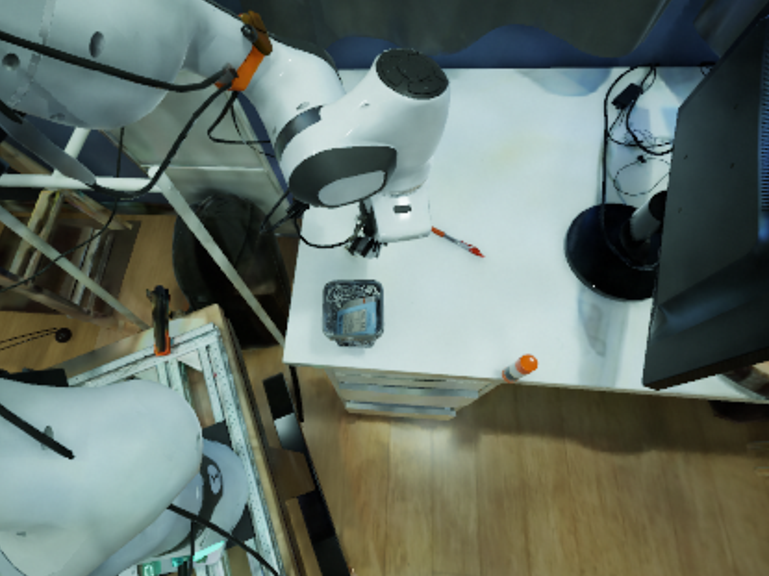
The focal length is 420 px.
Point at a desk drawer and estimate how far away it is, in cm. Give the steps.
Location: (399, 393)
Edge pixels: (339, 389), (476, 398)
Size in the image = sqrt((476 - 339)**2 + (398 - 389)**2) = 137 px
True size ~ 31.6 cm
Depth = focal length * true size / size in the image = 420 * 31.6 / 137 = 96.9 cm
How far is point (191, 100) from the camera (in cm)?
90.0
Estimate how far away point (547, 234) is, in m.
0.843
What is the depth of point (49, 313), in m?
1.683
